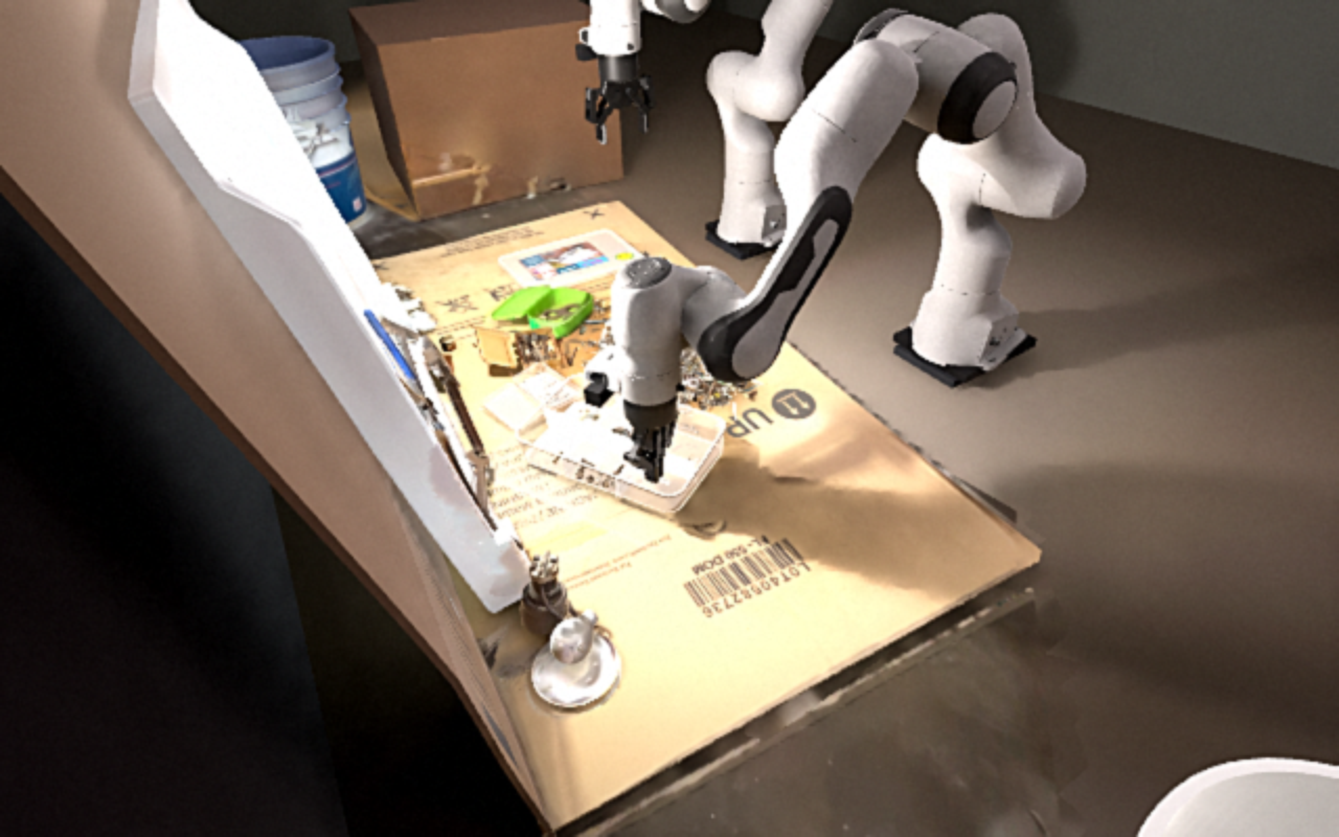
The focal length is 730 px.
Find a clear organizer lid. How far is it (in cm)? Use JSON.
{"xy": [595, 247], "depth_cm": 172.6}
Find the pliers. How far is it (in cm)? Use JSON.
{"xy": [432, 409], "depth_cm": 115.3}
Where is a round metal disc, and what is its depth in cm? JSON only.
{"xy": [599, 662], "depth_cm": 87.6}
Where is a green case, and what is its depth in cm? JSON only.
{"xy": [538, 298], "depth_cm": 147.6}
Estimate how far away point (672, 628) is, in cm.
91.2
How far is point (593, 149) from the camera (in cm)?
201.8
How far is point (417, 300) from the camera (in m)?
1.513
